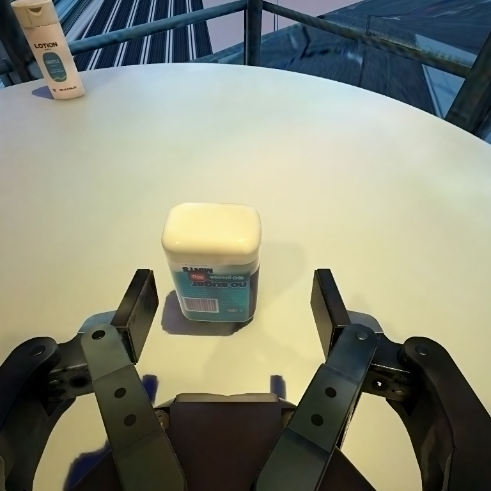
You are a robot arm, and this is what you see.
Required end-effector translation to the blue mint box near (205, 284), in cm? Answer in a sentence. That's 2 cm left, 3 cm down and 3 cm forward.
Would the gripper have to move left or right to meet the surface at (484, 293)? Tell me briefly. Should be right.
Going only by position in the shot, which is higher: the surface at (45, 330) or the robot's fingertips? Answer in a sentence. The robot's fingertips are higher in the shot.
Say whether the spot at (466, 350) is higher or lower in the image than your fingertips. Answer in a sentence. The spot at (466, 350) is lower in the image.
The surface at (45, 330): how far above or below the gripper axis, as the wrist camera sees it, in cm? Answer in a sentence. It's 8 cm down.
